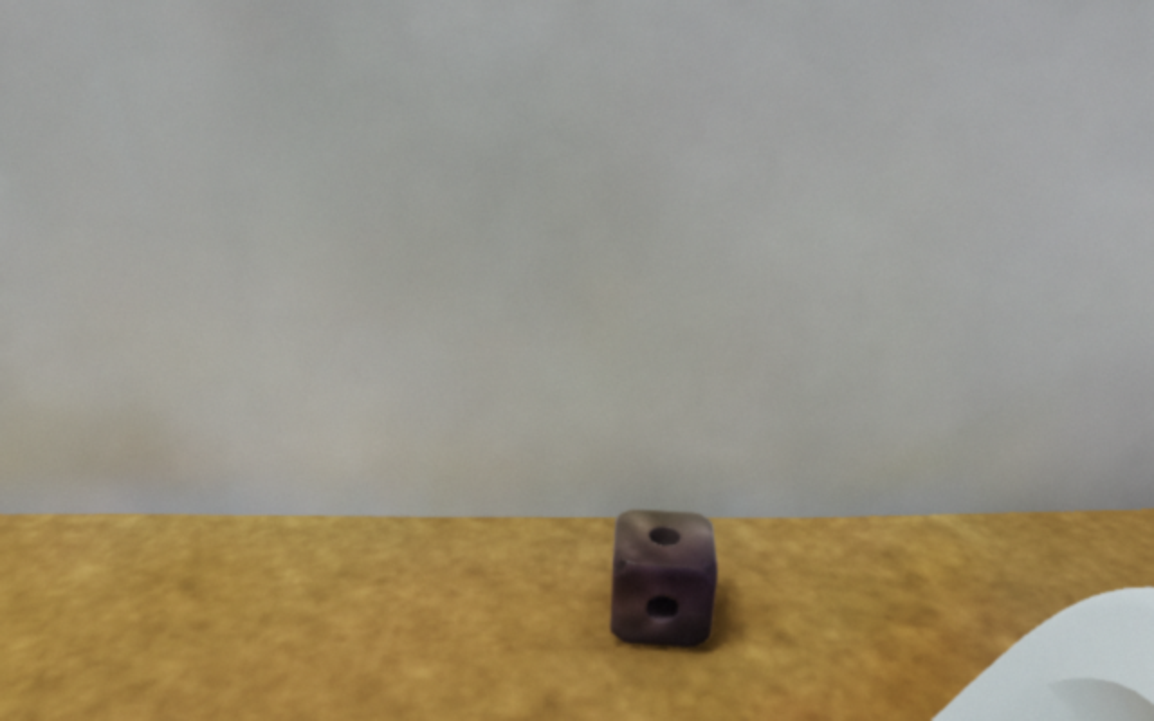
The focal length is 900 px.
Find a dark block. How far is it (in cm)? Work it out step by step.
Pixel: (651, 557)
Opposite edges: (660, 644), (668, 510)
Apparent span = sqrt((668 - 660)^2 + (644 - 510)^2) = 134 px
True span ≈ 4.7 cm
Depth = focal length * true span / apparent span = 900 * 4.7 / 134 = 31.6 cm
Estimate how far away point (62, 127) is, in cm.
30.4
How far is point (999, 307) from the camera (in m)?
0.348
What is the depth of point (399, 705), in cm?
29.0
